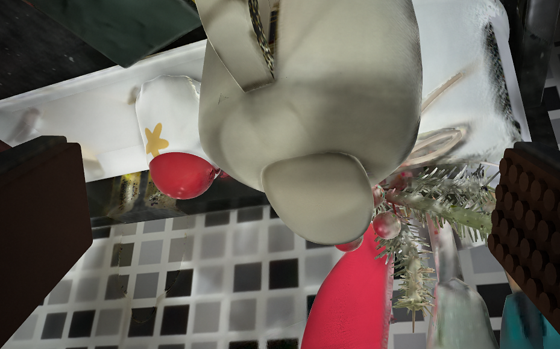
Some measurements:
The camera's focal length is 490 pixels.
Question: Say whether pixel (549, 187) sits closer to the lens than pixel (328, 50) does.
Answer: yes

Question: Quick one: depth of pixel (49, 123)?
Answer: ~42.5 centimeters

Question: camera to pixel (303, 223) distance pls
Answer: ~14.2 centimeters

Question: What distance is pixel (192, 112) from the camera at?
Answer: ~35.3 centimeters

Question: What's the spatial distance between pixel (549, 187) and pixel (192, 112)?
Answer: ~30.4 centimeters

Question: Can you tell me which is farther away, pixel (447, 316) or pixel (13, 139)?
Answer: pixel (13, 139)

